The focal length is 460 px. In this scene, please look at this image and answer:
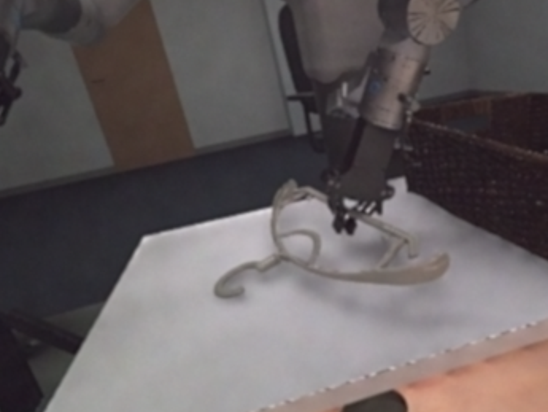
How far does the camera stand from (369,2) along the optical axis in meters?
0.79

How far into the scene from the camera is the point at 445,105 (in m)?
0.70

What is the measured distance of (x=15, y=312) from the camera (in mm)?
1511

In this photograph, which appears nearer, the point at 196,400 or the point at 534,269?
the point at 196,400

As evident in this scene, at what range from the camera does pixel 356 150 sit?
51.1cm

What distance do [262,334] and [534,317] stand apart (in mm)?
240

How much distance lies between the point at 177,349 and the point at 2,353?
1.29 meters

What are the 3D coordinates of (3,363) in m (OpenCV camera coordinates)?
(-0.762, 0.464, 1.511)

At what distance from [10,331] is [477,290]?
5.035 ft

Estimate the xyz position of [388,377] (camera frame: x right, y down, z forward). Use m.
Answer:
(0.088, 0.132, 0.338)

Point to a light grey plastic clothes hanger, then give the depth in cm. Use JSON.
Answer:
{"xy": [439, 264], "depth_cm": 36.8}

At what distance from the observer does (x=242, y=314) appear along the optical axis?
478 millimetres

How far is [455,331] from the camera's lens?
35.5 centimetres

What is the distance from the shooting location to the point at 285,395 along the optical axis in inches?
13.48

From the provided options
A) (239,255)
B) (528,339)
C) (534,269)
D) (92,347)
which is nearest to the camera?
(528,339)

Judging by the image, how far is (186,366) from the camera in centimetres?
41.5

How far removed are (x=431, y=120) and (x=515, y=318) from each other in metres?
0.43

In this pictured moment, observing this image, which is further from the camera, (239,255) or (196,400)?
(239,255)
